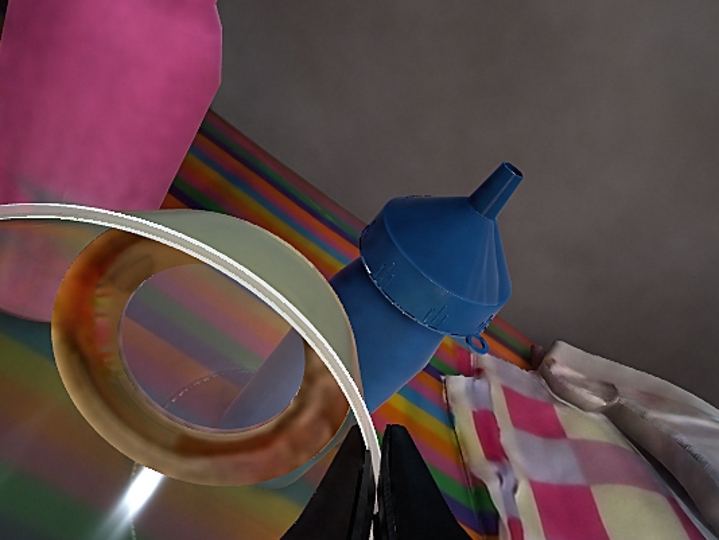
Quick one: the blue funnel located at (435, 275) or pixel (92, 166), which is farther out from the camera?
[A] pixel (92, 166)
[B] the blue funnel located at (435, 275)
A

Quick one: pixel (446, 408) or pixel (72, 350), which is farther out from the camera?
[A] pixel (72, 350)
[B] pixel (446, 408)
B

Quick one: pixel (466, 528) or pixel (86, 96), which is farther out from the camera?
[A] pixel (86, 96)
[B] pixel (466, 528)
B

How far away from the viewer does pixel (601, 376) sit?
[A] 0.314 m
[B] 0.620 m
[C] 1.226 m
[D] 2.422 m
B

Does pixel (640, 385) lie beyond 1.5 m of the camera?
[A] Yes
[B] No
B

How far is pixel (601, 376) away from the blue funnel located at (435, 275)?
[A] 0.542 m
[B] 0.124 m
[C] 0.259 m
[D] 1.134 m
A

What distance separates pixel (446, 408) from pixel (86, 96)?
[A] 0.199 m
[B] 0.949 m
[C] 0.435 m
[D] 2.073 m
C

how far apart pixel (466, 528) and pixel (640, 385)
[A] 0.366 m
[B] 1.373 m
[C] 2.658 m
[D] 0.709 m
A

